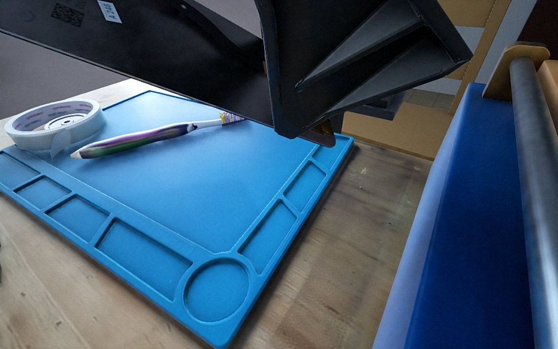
Q: For this image, determine the depth of the spot at pixel (490, 93). Answer in inches.
A: 6.4
Q: How far is the white tape roll at pixel (56, 138) from me, looking through this camera (inches)?
A: 10.8
Q: What depth does the camera see the toothbrush at pixel (163, 132) at (inches)?
A: 11.4
Q: Need to know the nearer one: the spot at pixel (59, 166) or the spot at pixel (105, 61).
A: spot at pixel (105, 61)
Q: Length of the straight line joining the toothbrush at pixel (163, 132) and the white tape roll at pixel (56, 138) (inches)?
A: 4.3
